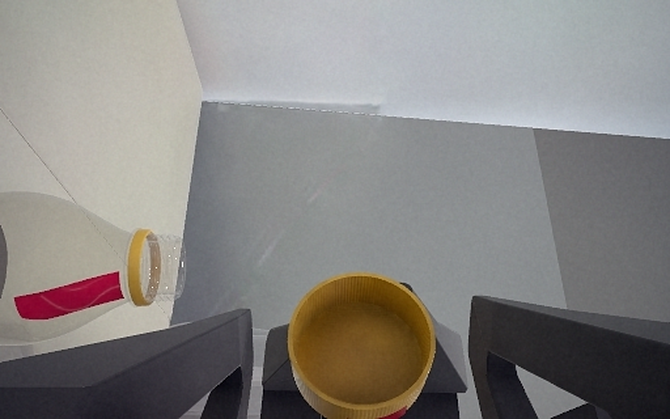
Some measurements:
Relative to the gripper, where exactly is the point at [445, 377]: left/right, above/below, ahead/behind? right 2.9 centimeters / down 3.9 centimeters / forward 4.2 centimeters
Relative to the gripper, where exactly is the point at [62, 15]: left/right, above/below, ahead/behind? left 22.3 centimeters / up 7.8 centimeters / forward 36.8 centimeters
Does the bottle at [100, 275] lie left or right of the jaws? left
Left/right offset of the point at [9, 151] with respect to the end effector? left 22.3 centimeters
Along the direction of approach, how far does the bottle at [100, 275] lie ahead of the tips? 8.7 centimeters
